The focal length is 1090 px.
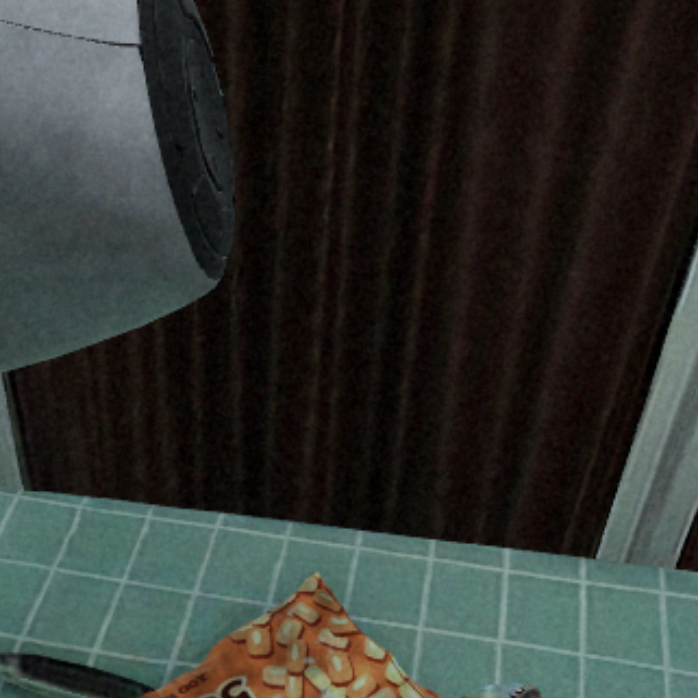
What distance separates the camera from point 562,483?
0.769m

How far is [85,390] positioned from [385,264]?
0.313m

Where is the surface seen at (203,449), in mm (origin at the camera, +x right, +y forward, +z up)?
(-120, 890, -82)

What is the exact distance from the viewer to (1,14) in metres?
0.199

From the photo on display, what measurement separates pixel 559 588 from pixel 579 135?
0.247 m

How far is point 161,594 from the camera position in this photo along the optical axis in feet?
1.789

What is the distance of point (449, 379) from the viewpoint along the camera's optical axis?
759 mm

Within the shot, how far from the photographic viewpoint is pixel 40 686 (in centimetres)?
48.1

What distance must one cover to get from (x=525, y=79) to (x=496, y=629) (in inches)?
11.68

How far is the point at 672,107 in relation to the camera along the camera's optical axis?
615 millimetres

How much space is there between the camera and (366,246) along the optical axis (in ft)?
2.401

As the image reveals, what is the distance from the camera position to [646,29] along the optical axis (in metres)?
0.602

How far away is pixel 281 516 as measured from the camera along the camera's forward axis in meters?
0.896

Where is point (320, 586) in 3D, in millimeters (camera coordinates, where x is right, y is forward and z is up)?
(-13, 522, -115)

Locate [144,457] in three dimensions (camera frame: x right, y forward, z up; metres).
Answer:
(-0.175, 0.925, -0.093)

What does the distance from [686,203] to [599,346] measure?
0.342 ft
